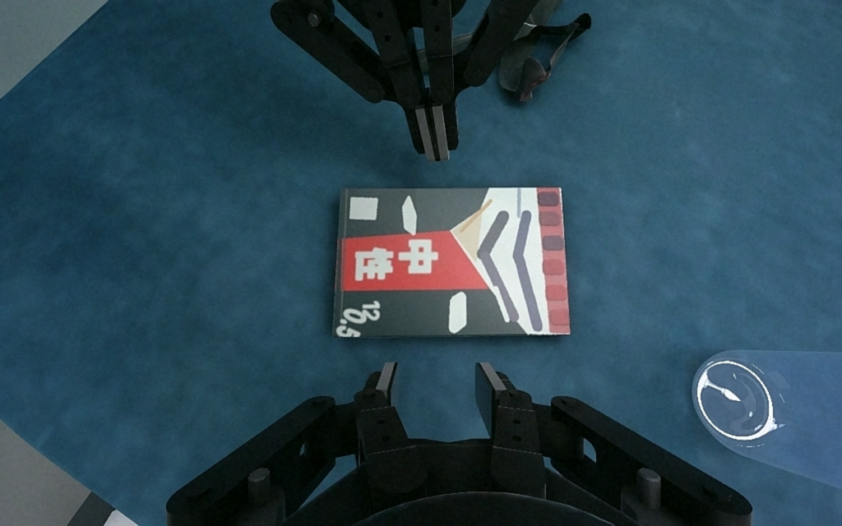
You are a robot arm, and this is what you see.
> how far to the spot at <460, 262> from the fingertips
Answer in a sentence.
The gap between the jaw tips and the spot at <460, 262> is about 74 millimetres.
> What is the separation between the fingertips and the spot at <520, 92>? Answer in a sentence.
The separation between the fingertips and the spot at <520, 92> measures 212 millimetres.
> How far up or down in the gripper frame must the TCP shift to be aligned with the spot at <427, 307>? Answer in a sentence.
Viewed through the wrist-mounted camera, the spot at <427, 307> is displaced vertically from the gripper's boresight by 35 millimetres up.
